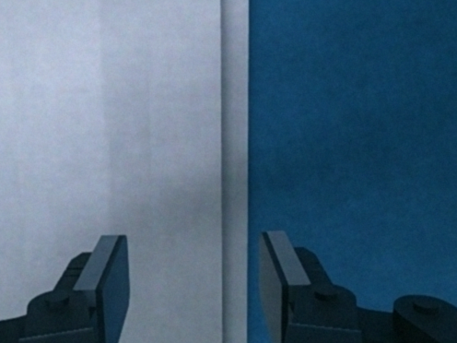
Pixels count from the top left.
Prompt: fingertips—the point at (425,163) distance?
Response: 13.5 cm

Prompt: What's the fingertip-to-target distance if the target is the point at (20,35)?
Response: 13.2 cm

Prompt: How far do the fingertips need to slide left or right to match up with the point at (139,195)?
Response: 2.4 cm to the left

Prompt: How far does the point at (139,195) lie from the point of view of this shot?
Response: 23.8 cm

